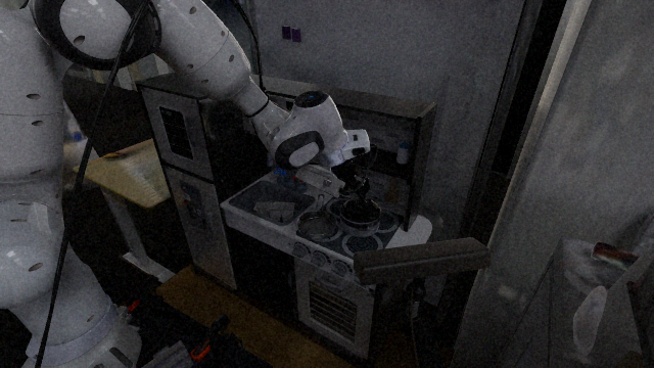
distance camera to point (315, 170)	0.770 metres
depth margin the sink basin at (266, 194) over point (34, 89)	0.847 metres
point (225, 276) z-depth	1.335 metres
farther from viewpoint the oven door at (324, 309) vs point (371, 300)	the oven door at (324, 309)
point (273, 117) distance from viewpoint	0.717 metres
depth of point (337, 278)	0.963 metres
